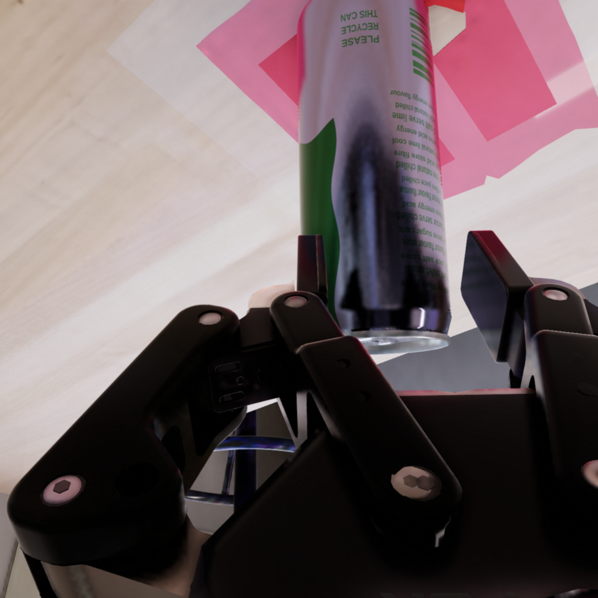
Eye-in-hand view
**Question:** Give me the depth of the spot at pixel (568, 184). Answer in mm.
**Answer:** 321 millimetres

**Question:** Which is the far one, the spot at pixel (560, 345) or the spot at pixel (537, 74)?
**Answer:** the spot at pixel (537, 74)

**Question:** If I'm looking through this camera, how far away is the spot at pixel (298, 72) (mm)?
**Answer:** 214 millimetres

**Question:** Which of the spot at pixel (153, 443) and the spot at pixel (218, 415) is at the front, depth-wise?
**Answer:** the spot at pixel (153, 443)

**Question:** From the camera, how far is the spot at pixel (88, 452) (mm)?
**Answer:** 84 millimetres

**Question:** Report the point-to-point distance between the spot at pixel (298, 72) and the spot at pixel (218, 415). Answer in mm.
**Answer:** 145 millimetres

